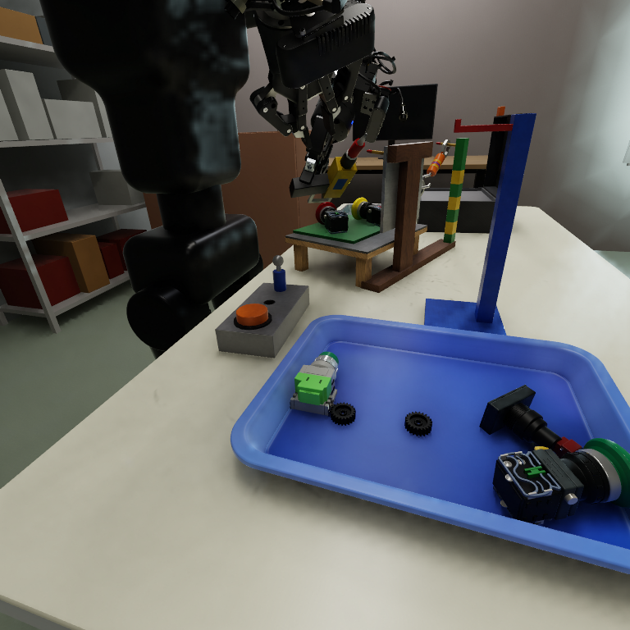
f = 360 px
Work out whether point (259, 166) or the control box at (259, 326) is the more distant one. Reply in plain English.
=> It's point (259, 166).
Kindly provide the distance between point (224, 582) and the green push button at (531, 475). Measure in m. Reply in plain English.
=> Approximately 0.192 meters.
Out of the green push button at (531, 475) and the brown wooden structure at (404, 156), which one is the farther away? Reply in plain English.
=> The brown wooden structure is deeper.
